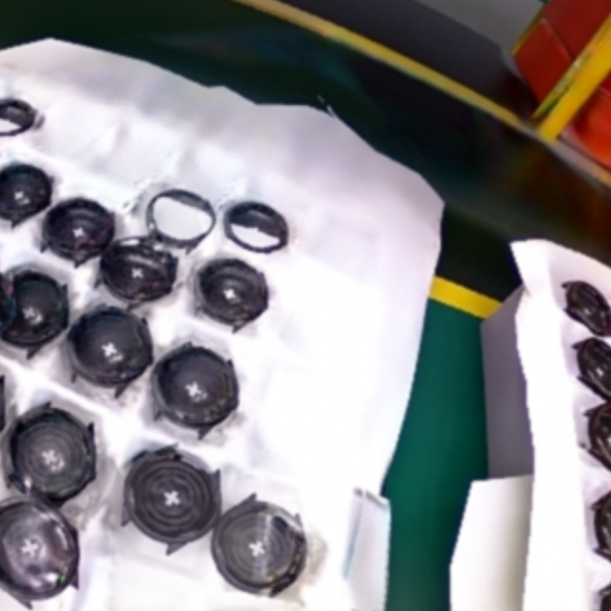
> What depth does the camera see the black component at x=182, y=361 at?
It's 10.4 in away.
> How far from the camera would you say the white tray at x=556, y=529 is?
Somewhere near 7.7 in.
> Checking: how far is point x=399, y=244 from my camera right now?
I'd say 14.7 in.
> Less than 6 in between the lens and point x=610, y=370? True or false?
false
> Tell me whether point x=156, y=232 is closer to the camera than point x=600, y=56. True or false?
true
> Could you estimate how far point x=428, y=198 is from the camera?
I'd say 17.1 in.
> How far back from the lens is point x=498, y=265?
About 17.5 in.
